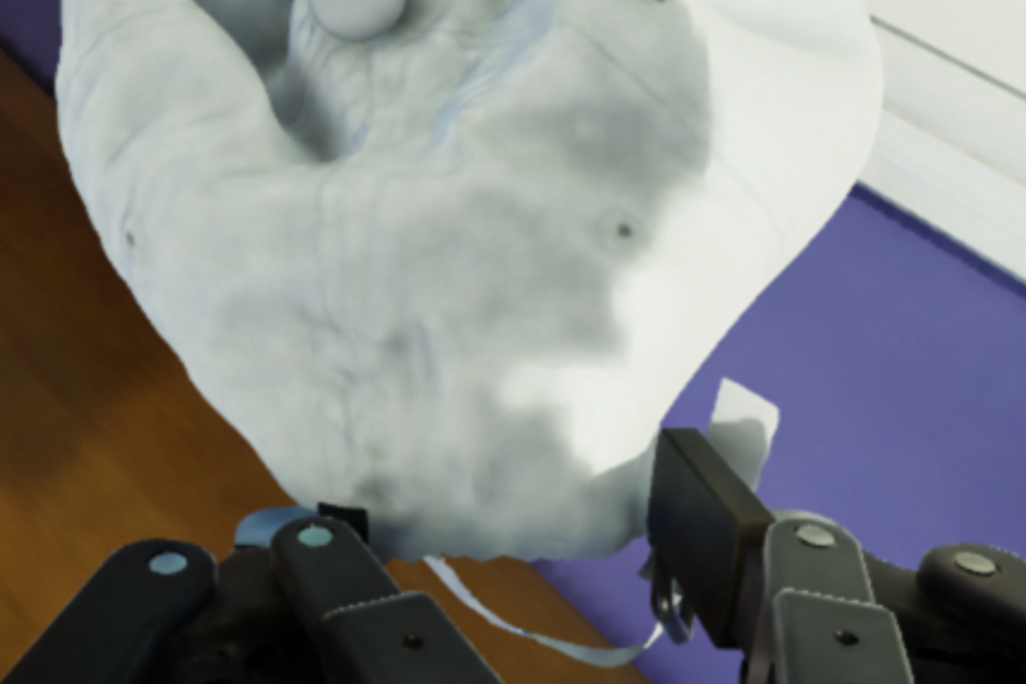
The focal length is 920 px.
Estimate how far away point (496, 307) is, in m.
0.124
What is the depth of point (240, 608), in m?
0.114
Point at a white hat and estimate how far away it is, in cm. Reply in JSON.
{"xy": [536, 58], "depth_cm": 13.1}
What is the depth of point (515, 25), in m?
0.146
